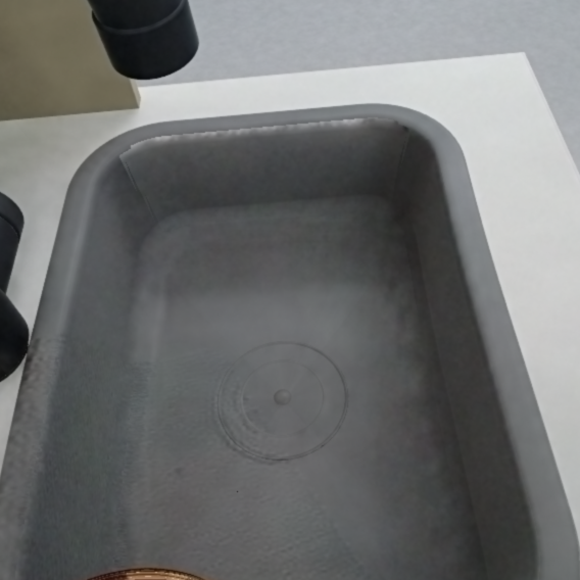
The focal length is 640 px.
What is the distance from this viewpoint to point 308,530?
25.8 centimetres

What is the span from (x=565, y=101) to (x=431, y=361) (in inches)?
48.62

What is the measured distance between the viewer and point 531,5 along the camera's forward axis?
1547 millimetres

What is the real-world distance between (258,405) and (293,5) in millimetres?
1540

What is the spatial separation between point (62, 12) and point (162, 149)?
72mm

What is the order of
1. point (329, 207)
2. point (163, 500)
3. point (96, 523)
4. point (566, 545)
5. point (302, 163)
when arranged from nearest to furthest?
point (566, 545) < point (96, 523) < point (163, 500) < point (302, 163) < point (329, 207)

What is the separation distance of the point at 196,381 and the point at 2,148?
149 millimetres

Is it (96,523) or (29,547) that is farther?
(96,523)

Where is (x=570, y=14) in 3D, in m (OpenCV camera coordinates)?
(0.666, -0.654, 1.512)

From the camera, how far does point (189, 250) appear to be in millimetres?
351

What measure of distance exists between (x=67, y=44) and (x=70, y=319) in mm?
134

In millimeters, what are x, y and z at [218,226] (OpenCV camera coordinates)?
(-40, -35, 355)

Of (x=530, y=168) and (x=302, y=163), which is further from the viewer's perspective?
(x=302, y=163)

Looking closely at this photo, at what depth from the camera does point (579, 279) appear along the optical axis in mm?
244

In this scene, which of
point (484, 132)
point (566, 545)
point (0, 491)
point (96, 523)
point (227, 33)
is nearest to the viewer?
point (566, 545)

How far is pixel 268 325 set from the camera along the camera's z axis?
0.318 meters

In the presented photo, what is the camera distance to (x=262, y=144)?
312 millimetres

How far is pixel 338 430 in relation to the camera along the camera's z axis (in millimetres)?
282

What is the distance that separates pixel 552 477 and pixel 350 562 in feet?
0.305

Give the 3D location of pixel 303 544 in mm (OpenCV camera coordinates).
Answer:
(6, 102, 255)

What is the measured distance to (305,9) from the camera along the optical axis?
1608 millimetres

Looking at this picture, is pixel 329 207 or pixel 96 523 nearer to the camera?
pixel 96 523

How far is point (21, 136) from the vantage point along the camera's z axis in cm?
32.0
